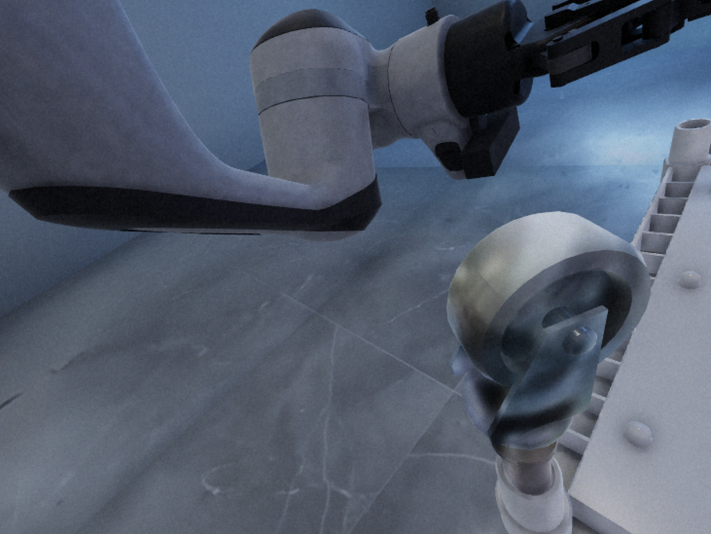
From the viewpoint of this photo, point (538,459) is ninety-three millimetres away.
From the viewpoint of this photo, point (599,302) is seventy-two millimetres away.
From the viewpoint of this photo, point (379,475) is seven hundred forty-six millimetres away.
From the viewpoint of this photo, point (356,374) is nine hundred eighty-seven millimetres away.
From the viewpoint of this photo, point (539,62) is two hundred twenty millimetres away.
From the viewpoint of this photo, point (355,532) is six hundred seventy-seven millimetres away.
